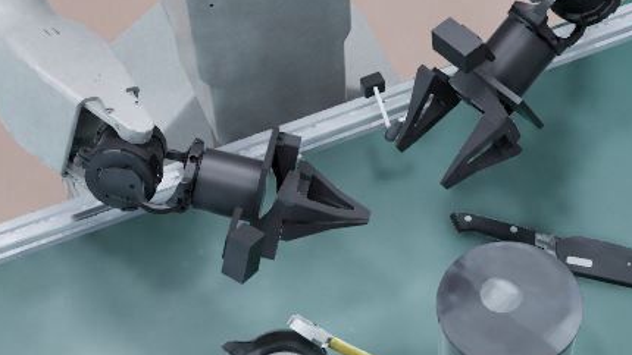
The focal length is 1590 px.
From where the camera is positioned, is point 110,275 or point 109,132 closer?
point 109,132

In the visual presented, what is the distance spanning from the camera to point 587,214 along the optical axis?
167.0 cm

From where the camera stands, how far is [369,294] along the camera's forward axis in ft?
5.337

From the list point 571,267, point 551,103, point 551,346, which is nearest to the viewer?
point 551,346

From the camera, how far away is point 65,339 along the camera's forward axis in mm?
1613

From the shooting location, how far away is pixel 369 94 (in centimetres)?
172.8

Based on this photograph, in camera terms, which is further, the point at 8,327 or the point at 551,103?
the point at 551,103

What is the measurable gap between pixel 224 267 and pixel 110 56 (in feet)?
0.785

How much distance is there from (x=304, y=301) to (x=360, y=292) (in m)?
0.058

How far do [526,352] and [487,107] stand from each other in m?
0.217

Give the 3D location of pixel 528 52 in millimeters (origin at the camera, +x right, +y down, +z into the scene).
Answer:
(188, -111, 1405)

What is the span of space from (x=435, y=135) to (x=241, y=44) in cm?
23.5

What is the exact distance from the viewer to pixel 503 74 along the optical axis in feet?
4.611

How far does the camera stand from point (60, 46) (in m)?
1.443

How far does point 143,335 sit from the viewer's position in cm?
161.2

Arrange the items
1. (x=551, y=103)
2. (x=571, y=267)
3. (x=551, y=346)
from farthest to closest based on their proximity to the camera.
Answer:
1. (x=551, y=103)
2. (x=571, y=267)
3. (x=551, y=346)

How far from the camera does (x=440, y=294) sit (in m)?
1.409

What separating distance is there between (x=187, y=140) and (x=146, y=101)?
0.078 metres

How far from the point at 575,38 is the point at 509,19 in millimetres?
76

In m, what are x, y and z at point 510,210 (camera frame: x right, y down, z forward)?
(0.206, 0.035, 1.677)

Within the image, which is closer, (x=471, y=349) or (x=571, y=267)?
(x=471, y=349)

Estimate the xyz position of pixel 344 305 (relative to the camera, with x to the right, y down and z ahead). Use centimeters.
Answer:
(2.9, 13.1, 162.0)

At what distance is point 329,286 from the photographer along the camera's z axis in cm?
163.4
